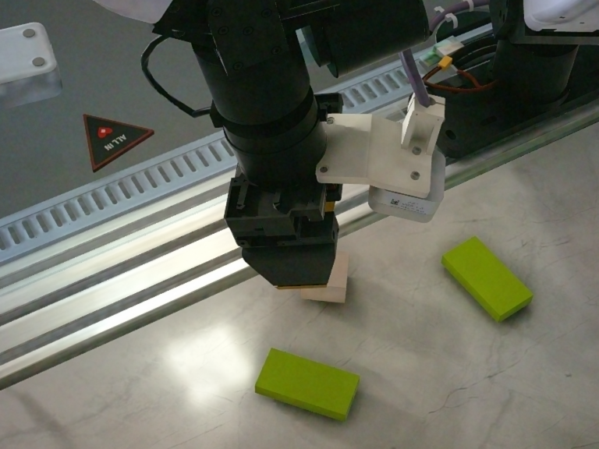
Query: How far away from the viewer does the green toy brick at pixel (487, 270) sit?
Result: 78.6 centimetres
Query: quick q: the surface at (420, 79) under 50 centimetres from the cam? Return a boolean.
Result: false
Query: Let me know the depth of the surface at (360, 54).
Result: 60.7 centimetres
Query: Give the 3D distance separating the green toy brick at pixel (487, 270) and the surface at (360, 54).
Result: 24.3 centimetres
